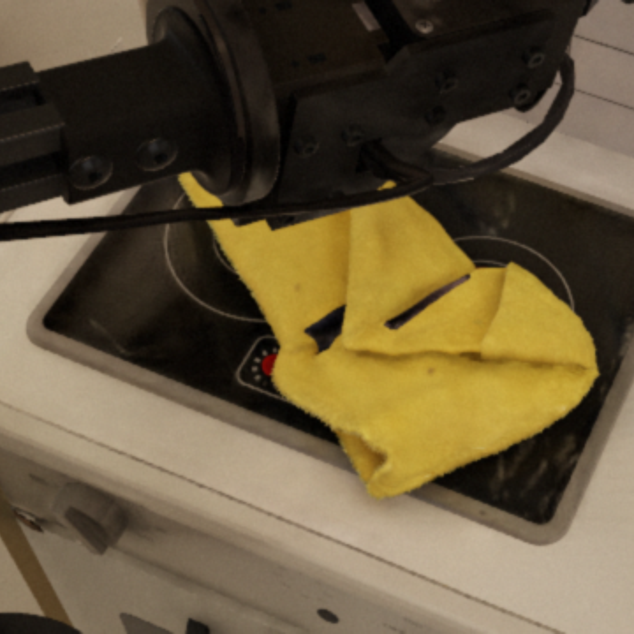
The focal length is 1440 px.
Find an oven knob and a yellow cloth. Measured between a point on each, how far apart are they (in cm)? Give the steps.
Oven knob: pixel (90, 529), depth ≈ 68.2 cm
Yellow cloth: pixel (375, 287), depth ≈ 67.6 cm
Gap across the image ≈ 17.8 cm
Depth gap = 68.2 − 67.6 = 0.6 cm
Distance = √(gap across the image² + depth gap²) = √(17.8² + 0.6²) = 17.8 cm
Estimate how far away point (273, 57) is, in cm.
30.0
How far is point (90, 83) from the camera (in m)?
0.28
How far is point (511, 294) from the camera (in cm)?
67.3
